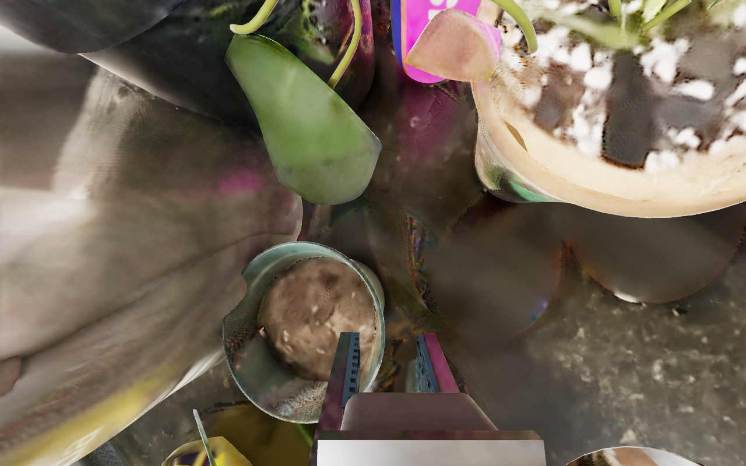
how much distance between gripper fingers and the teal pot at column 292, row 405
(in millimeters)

66 mm

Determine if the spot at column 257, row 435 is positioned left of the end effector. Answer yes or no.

yes

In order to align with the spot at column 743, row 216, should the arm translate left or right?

right

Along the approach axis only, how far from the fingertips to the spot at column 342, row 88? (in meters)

0.107 m

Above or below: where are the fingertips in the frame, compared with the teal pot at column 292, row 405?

above

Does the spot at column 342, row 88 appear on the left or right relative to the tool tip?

left

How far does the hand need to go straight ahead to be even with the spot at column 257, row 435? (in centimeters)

7.3 cm

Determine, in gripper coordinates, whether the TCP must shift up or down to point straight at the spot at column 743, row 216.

up

